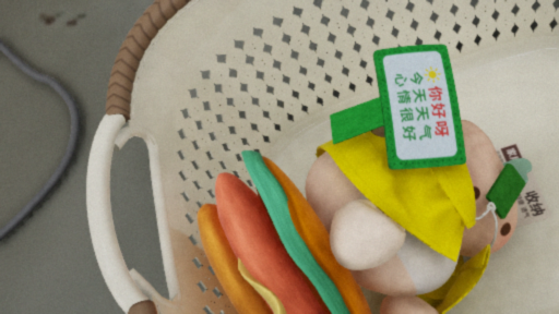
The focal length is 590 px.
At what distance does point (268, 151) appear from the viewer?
1.335 feet

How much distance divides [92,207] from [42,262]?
0.723 ft

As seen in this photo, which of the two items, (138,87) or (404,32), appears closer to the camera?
(138,87)

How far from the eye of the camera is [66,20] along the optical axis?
0.545m

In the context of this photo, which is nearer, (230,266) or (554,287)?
(230,266)

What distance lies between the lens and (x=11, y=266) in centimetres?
44.9

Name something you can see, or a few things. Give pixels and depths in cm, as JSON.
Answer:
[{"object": "grey cable", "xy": [74, 115], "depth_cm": 48.4}, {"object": "colourful plush toy", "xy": [401, 155], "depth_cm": 25.5}]

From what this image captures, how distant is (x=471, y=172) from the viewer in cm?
28.2

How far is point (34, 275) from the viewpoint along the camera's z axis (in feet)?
1.443

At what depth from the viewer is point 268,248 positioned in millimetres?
246

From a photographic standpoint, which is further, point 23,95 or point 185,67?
point 23,95

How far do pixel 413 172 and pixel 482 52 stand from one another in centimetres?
16.2

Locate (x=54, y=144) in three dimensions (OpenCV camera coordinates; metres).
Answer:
(-0.185, -0.010, 0.487)

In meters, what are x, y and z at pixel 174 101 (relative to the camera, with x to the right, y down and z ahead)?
(-0.057, -0.030, 0.319)

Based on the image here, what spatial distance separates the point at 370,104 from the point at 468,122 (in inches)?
2.67

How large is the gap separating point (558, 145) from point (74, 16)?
1.375 feet

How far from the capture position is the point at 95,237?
0.247 metres

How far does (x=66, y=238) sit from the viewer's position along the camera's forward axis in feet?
1.459
